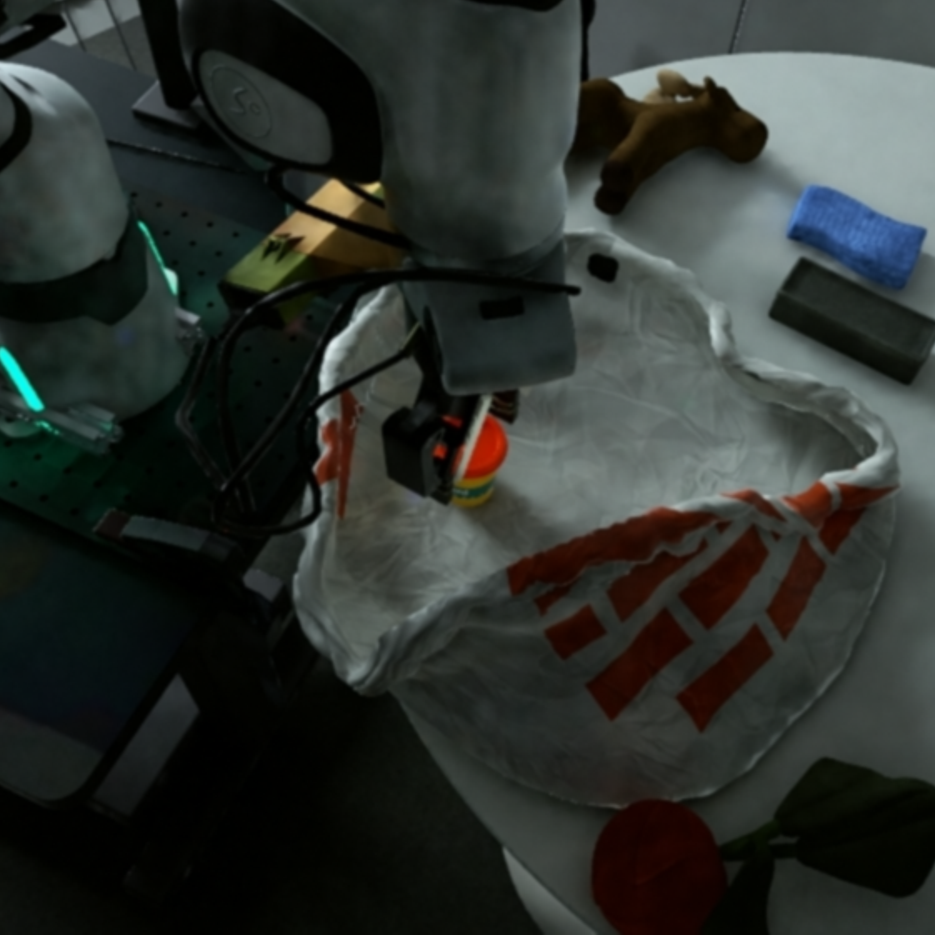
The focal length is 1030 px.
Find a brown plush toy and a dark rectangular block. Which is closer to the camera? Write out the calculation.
Brown plush toy: pixel (732, 127), depth ≈ 90.6 cm
Dark rectangular block: pixel (865, 322), depth ≈ 79.7 cm
Compare the depths: 79.7 < 90.6
Closer: dark rectangular block
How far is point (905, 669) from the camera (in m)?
0.669
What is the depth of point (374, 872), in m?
1.585
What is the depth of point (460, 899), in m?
1.575
